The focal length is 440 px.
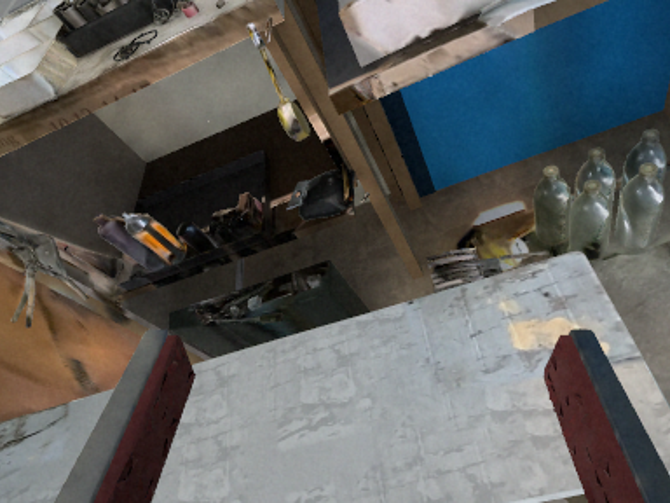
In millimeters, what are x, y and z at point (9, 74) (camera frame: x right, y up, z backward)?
(-491, 269, -715)

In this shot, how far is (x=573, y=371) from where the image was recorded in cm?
9.2

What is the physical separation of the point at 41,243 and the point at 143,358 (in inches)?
35.71

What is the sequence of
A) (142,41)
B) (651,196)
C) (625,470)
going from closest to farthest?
(625,470), (142,41), (651,196)

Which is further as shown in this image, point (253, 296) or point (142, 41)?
point (253, 296)

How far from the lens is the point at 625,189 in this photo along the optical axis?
0.949m

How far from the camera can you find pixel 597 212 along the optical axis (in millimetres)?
937

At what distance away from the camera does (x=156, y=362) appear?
9.9cm

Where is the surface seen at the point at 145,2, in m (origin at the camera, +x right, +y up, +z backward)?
(-0.264, 0.349, -0.646)

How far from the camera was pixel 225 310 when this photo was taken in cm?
105.7

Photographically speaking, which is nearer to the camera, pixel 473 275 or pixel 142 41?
pixel 142 41

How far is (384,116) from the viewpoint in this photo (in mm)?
1127

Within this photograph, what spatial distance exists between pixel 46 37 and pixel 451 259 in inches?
35.39

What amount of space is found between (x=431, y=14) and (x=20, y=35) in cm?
69.0

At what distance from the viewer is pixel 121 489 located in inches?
3.16

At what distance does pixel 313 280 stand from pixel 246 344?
0.964 ft

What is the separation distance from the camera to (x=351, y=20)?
2.144 feet
